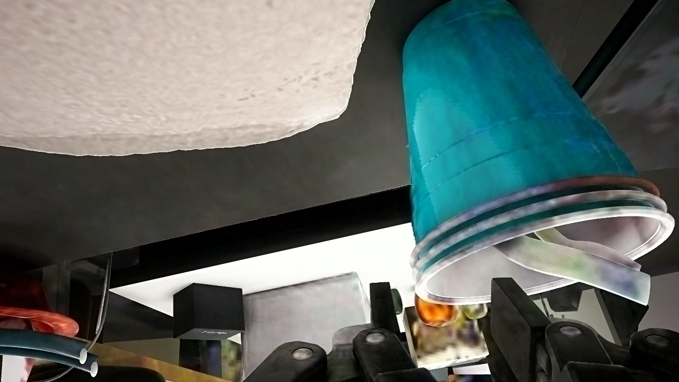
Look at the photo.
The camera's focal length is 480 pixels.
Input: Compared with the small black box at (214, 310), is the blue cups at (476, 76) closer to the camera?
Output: Yes
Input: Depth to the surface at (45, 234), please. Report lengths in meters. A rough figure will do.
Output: 0.36
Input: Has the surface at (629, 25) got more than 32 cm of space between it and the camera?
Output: No
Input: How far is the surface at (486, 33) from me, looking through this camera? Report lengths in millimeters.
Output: 200
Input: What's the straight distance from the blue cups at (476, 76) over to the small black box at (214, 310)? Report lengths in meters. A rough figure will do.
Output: 0.66
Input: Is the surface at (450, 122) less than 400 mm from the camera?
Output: Yes
